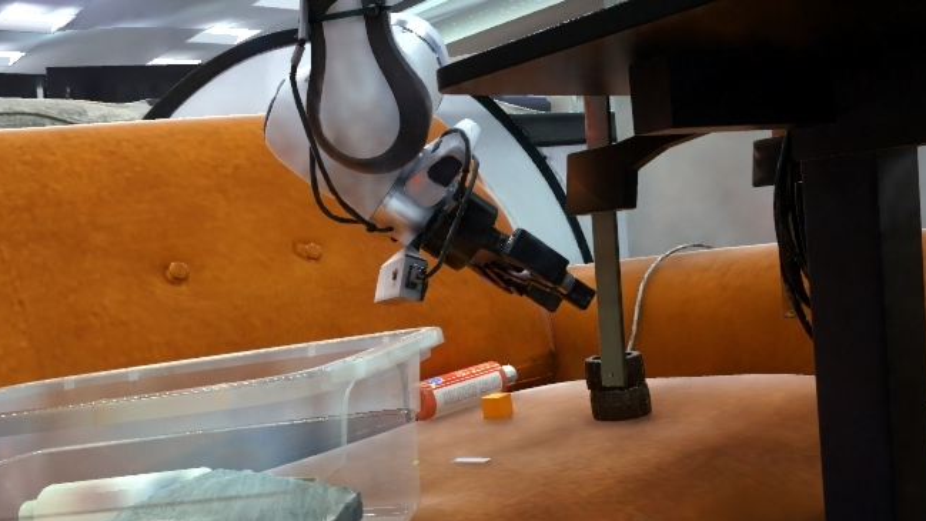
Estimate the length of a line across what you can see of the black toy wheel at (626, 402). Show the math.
Real size ≈ 5.8 cm
Edge pixels: (592, 408), (650, 399)
Size in the image = √((650 − 592)² + (408 − 399)²) = 59 px
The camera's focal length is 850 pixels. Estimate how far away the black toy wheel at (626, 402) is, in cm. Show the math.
Depth = focal length × real size ÷ size in the image = 850 × 5.8 ÷ 59 = 83.6 cm
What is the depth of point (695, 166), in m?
1.308
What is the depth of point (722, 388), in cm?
92.8
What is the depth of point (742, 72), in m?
0.485
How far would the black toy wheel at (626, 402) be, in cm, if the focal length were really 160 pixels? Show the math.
Depth = focal length × real size ÷ size in the image = 160 × 5.8 ÷ 59 = 15.7 cm
